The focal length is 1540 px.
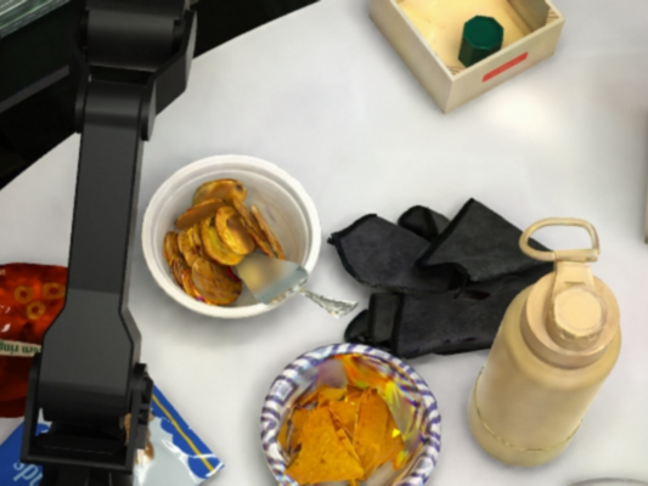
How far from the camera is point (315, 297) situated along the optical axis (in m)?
1.239

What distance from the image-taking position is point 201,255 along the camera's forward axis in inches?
53.30

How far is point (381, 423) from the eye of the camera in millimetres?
1313

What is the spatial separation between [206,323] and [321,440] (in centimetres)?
16.6

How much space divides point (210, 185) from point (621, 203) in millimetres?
382

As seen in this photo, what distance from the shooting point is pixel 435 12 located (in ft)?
4.935

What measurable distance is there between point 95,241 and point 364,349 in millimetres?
356

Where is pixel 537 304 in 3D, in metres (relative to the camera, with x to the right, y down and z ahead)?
(0.155, 0.045, 1.120)

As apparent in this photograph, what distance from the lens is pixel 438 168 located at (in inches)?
56.47

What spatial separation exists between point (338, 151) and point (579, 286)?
39.4cm

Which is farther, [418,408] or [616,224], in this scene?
[616,224]

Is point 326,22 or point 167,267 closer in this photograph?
point 167,267

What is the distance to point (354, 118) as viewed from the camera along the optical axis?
1.453 metres

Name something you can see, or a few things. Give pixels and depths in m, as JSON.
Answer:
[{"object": "corn chip", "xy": [314, 464], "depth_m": 1.256}, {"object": "beige water bottle", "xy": [542, 413], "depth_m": 1.188}, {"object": "brown snack", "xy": [217, 277], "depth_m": 1.354}]

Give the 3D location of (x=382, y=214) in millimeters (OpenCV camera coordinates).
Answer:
(53, -26, 1410)

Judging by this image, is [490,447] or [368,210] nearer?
[490,447]

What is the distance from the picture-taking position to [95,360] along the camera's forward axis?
101.9cm

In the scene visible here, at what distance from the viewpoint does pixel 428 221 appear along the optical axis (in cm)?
138.7
